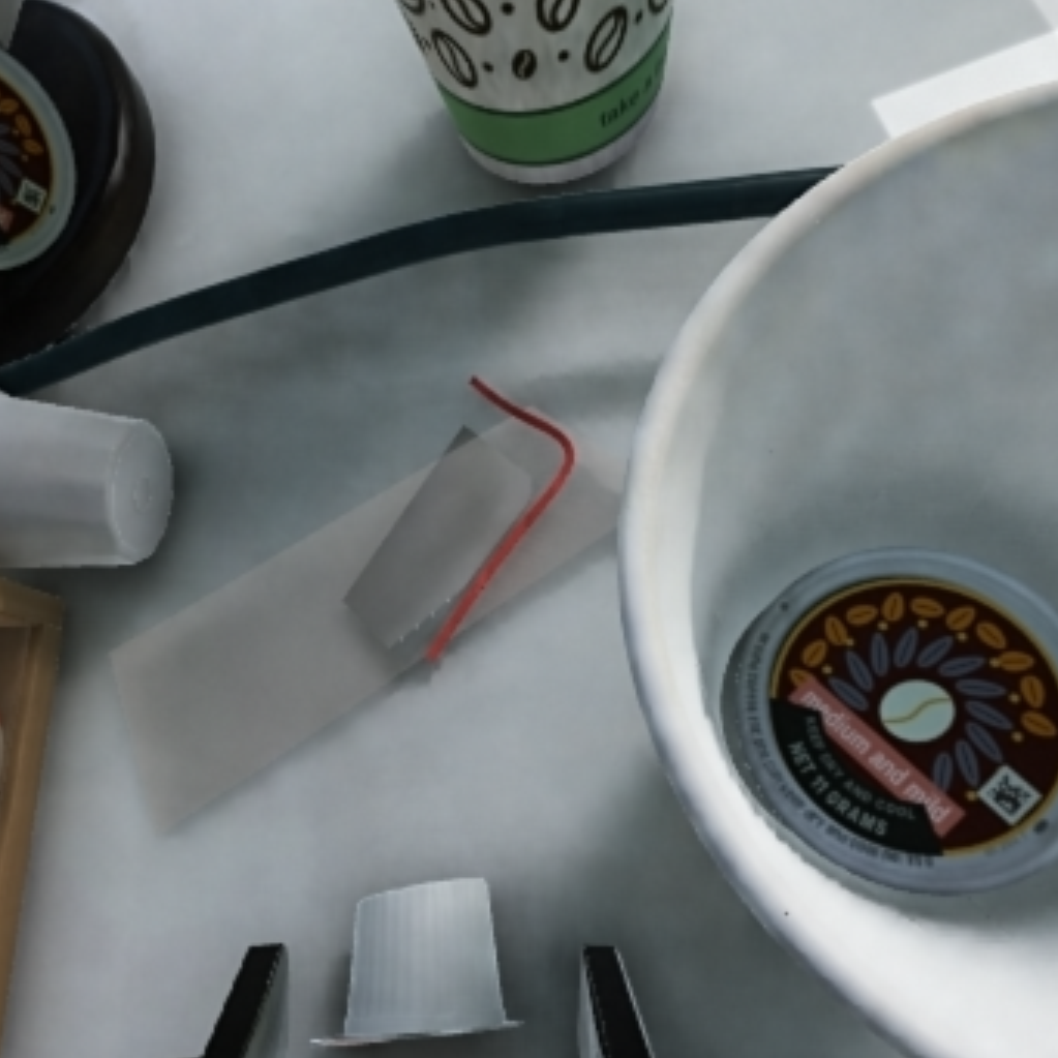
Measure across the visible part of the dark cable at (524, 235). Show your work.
True size ≈ 18.5 cm
Edges: (41, 351), (810, 167)
Apparent size = √((810 - 41)² + (351 - 167)²) = 791 px
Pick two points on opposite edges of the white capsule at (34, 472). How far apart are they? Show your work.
True size ≈ 4.0 cm
Edges: (12, 567), (51, 403)
Apparent size = √((51 - 12)² + (567 - 403)²) = 169 px
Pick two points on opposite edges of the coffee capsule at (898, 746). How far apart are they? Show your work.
True size ≈ 5.0 cm
Edges: (803, 842), (1046, 599)
Apparent size = √((1046 - 803)² + (842 - 599)²) = 344 px
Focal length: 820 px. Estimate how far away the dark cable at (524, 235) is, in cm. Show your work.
Depth = focal length · true size / apparent size = 820 · 18.5 / 791 = 19.2 cm
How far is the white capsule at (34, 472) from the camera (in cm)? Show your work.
Depth = focal length · true size / apparent size = 820 · 4.0 / 169 = 19.4 cm
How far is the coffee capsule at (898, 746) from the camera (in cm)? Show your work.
Depth = focal length · true size / apparent size = 820 · 5.0 / 344 = 11.9 cm
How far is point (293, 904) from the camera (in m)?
0.184
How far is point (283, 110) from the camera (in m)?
0.252
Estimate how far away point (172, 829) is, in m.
0.196
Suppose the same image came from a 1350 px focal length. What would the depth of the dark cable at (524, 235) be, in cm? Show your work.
Depth = focal length · true size / apparent size = 1350 · 18.5 / 791 = 31.6 cm
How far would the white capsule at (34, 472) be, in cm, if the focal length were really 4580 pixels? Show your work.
Depth = focal length · true size / apparent size = 4580 · 4.0 / 169 = 108.4 cm
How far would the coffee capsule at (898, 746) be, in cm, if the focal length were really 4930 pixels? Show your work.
Depth = focal length · true size / apparent size = 4930 · 5.0 / 344 = 71.7 cm
